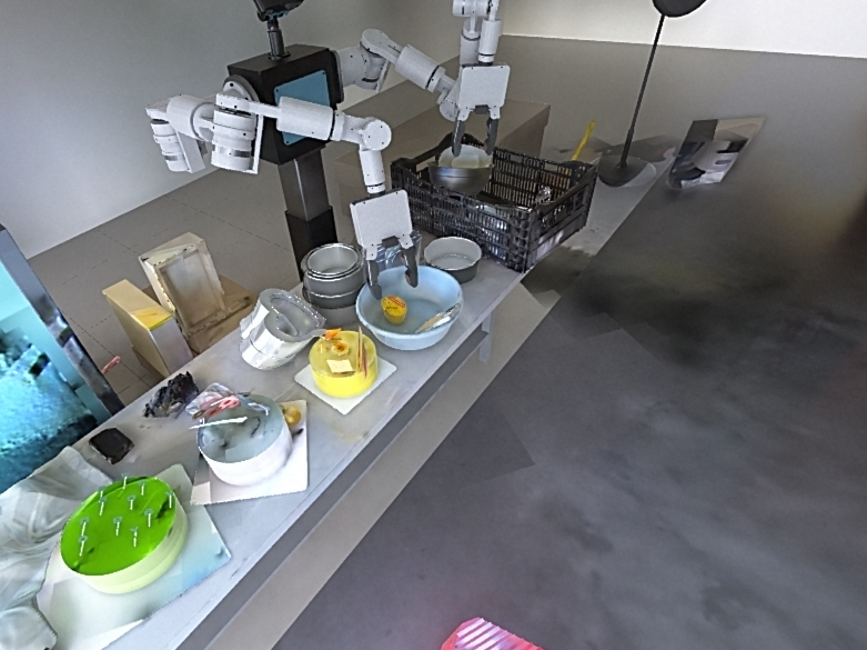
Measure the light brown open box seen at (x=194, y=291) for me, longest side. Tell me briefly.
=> around 1.3 feet
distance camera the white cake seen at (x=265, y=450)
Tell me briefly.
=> 3.4 feet from the camera.
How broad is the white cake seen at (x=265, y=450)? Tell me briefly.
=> Just about 0.8 feet.
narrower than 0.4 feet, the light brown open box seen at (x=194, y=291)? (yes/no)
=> no
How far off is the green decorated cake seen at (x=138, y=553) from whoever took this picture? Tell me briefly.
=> Looks like 3.0 feet.
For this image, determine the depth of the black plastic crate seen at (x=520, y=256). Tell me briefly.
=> Its depth is about 5.1 feet.
